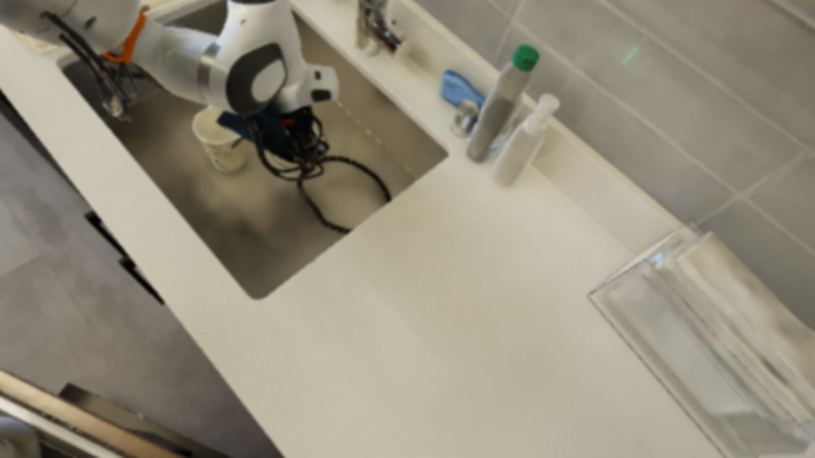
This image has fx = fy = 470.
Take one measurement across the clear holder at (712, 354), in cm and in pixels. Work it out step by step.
True span ≈ 19.8 cm
Edges: (687, 414), (798, 320)
Span in the image = √((798 − 687)² + (414 − 320)²) = 145 px
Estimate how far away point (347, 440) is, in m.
0.59
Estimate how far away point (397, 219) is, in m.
0.74
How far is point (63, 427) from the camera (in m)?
0.62
